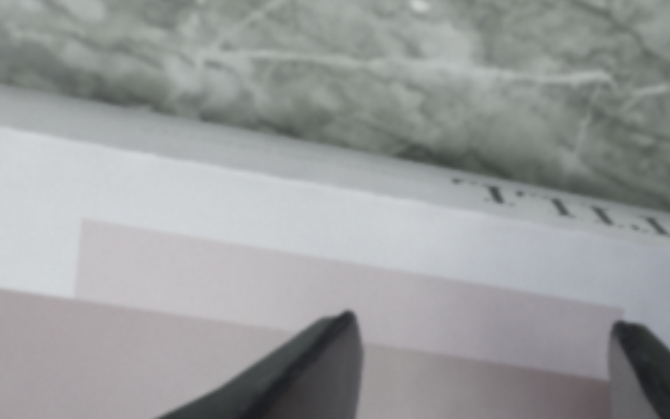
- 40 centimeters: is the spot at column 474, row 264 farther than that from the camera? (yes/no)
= No.
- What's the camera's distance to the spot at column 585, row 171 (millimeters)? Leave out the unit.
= 218
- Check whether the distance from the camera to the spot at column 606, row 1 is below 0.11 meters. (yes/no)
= No.
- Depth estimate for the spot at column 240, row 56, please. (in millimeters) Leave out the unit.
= 217
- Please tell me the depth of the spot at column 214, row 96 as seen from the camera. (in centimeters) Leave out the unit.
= 22.0
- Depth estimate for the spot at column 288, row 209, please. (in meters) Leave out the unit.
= 0.185
